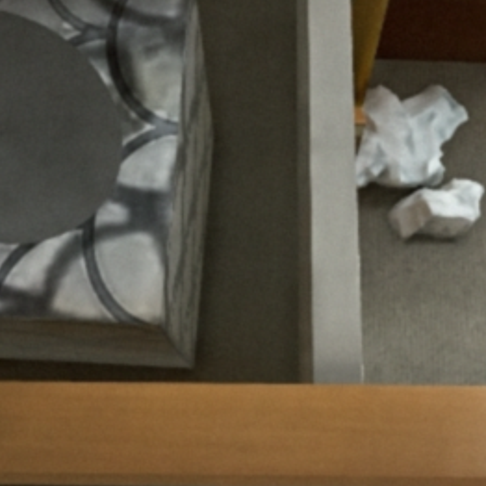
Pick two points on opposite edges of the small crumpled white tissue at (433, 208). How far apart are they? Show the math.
Real span ≈ 11.1 cm
Edge pixels: (388, 212), (478, 206)
Apparent span = √((478 − 388)² + (212 − 206)²) = 90 px
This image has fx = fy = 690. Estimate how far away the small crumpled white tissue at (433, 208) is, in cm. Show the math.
Depth = focal length × real span / apparent span = 690 × 11.1 / 90 = 85.1 cm
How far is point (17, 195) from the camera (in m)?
0.197
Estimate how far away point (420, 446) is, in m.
0.124
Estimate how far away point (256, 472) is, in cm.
11.8
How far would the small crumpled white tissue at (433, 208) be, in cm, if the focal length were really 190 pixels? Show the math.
Depth = focal length × real span / apparent span = 190 × 11.1 / 90 = 23.4 cm
